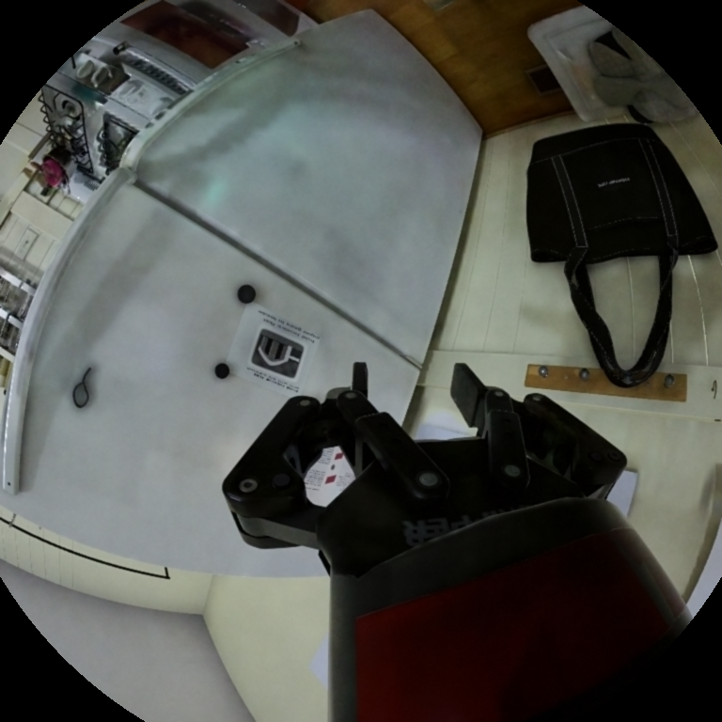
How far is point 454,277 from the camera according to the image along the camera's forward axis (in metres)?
0.780

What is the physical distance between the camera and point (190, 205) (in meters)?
0.327

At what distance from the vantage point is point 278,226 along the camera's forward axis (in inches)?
16.53

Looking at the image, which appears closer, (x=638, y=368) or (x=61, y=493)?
(x=61, y=493)

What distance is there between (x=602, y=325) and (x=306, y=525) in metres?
0.482

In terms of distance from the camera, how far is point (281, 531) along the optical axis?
0.069m

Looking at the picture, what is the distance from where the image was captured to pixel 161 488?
0.321 metres

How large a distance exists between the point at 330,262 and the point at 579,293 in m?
0.441

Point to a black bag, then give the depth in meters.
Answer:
[577,204], 0.448 meters

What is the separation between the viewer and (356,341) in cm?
53.4

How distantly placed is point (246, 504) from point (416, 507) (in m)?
0.044

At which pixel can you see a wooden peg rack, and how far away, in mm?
(564, 376), 430 mm

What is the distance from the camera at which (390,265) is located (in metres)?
0.579

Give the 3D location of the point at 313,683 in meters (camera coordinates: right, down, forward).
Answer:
(-0.136, 0.927, 0.446)

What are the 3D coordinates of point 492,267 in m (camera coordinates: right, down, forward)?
(0.350, -0.250, 0.692)

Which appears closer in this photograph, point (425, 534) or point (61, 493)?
point (425, 534)

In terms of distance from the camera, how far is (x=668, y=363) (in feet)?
0.945

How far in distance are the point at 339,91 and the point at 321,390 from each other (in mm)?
669

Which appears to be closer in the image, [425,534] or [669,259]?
[425,534]
